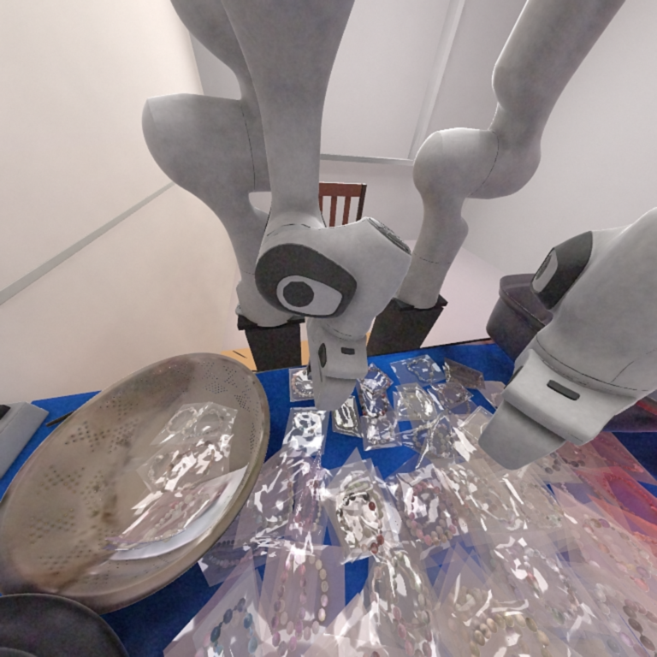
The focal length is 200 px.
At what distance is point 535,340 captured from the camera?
224 mm

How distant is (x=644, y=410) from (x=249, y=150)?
0.71 m

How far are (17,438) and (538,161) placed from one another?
101.3 centimetres

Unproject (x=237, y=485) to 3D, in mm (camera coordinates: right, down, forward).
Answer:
(-122, 210, 266)

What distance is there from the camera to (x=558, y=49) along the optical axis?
0.878 ft

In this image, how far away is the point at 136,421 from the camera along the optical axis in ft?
1.05

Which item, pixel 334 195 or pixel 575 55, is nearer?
pixel 575 55

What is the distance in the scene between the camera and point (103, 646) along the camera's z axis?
0.14 metres

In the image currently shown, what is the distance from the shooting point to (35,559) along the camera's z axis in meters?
0.18

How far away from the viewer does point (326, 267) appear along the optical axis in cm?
19.9

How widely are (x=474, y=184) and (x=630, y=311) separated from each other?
380 mm

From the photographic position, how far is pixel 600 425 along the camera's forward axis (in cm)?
16.7

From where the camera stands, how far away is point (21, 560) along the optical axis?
17.9cm

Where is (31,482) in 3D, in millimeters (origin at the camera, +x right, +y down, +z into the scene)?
(-325, 168, 217)

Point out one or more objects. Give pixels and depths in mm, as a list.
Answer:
- perforated bowl (54,529): 210 mm
- bagged bracelet (541,513): 252 mm

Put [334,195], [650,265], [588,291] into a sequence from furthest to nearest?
1. [334,195]
2. [588,291]
3. [650,265]

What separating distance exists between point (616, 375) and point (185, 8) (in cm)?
53.1

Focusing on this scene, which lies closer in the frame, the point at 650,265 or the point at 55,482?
the point at 650,265
